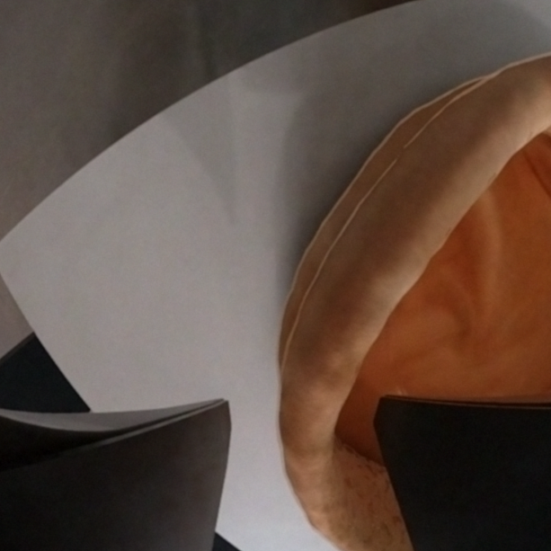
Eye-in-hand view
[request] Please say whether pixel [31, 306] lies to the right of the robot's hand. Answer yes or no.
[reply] No
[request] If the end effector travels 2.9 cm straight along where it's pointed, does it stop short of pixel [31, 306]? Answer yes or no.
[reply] Yes
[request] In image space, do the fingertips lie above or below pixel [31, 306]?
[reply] Below
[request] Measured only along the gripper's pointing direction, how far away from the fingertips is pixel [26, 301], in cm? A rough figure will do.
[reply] 6 cm
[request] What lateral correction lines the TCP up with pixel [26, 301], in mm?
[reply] 140 mm left
